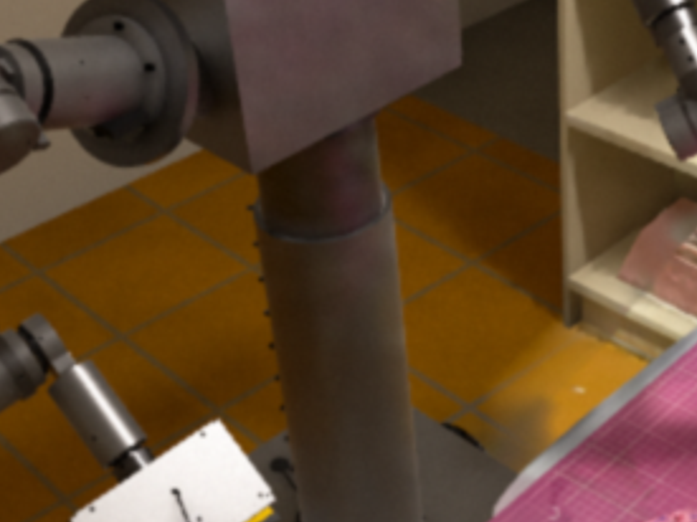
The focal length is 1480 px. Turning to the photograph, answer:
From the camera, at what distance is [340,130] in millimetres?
1520

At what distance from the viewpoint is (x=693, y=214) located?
2618 mm

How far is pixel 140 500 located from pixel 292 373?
56.2 centimetres

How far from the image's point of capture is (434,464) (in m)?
2.101

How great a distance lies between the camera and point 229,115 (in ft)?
4.685

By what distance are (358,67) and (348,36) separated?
0.039 meters

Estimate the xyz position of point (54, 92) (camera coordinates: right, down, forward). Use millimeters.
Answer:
(-250, -144, 1262)

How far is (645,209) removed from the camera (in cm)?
283.8

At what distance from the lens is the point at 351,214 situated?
1.598 meters

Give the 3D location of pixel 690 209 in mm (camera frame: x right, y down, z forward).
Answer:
(612, -93, 2627)

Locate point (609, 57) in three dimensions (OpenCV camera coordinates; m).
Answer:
(0.457, -0.357, 2.566)

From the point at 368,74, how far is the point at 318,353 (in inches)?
13.90

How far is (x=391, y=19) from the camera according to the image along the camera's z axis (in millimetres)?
1493

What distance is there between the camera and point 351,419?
5.717ft

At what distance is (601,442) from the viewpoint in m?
1.493
